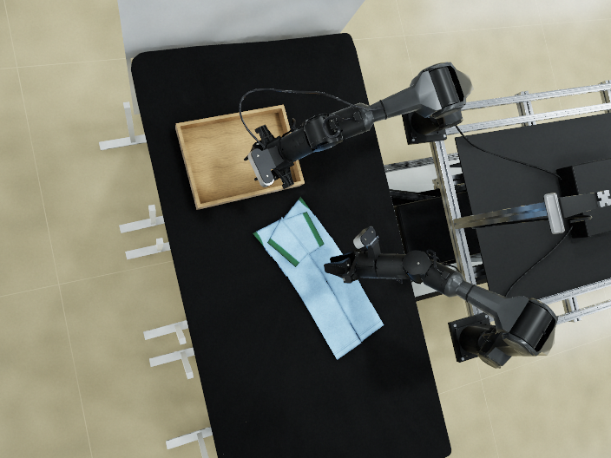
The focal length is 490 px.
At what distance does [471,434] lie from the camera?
218.2cm

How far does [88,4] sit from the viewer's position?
73.81 inches

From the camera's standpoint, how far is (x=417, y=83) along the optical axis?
952 millimetres

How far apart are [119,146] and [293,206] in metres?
0.918

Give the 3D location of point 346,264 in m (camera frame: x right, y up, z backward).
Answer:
(0.096, -0.083, -1.148)

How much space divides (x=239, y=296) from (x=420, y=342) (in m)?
0.515

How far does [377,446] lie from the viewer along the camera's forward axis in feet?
4.247

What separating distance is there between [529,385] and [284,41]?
1.908 m

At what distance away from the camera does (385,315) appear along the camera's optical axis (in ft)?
4.377

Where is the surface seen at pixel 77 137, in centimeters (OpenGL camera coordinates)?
(-84.1, 33.8, -182.4)

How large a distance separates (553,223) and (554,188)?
647 millimetres

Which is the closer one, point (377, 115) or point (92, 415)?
point (377, 115)

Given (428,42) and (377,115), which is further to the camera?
(428,42)

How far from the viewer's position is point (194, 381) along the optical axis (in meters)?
1.868

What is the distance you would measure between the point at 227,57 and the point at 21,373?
129.2cm

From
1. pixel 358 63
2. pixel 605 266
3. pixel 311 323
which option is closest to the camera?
pixel 311 323

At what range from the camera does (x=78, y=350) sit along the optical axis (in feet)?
5.787

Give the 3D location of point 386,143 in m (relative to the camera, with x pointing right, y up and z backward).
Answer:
(0.360, 0.379, -2.188)

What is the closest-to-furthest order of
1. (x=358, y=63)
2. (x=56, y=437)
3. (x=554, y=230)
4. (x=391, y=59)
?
(x=554, y=230) < (x=358, y=63) < (x=56, y=437) < (x=391, y=59)

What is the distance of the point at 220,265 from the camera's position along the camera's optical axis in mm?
1220

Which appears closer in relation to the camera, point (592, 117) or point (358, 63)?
point (358, 63)

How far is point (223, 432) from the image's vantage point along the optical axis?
118.7cm

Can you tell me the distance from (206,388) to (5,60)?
1.428m
